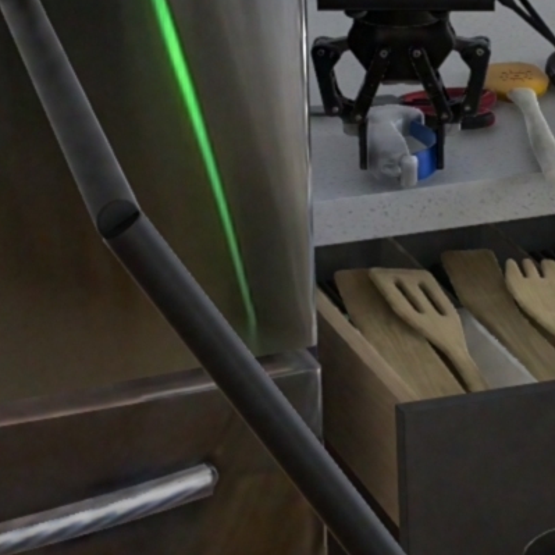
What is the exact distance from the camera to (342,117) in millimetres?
2249

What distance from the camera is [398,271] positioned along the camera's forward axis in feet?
7.556

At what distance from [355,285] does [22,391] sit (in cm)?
42.5

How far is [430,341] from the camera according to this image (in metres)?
2.233

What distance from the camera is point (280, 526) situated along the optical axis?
2.061 m

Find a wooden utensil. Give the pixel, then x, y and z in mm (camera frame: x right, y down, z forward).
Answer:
(494, 295), at (174, 14, 2295)

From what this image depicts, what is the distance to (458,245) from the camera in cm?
250.7

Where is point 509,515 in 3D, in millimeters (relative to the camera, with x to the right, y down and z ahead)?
(162, 166, 1996)

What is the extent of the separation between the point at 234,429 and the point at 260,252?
5.09 inches

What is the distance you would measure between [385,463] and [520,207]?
0.295m

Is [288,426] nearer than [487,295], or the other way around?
[288,426]

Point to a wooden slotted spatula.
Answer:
(427, 326)

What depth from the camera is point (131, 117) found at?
6.302 feet

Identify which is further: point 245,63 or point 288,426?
point 245,63

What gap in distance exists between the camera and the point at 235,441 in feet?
6.641

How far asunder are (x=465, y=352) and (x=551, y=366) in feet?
0.221

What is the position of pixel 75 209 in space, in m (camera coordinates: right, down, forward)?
(-0.135, -0.046, 1.927)

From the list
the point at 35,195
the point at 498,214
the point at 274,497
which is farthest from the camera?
the point at 498,214

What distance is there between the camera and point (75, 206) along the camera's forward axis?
192.7cm
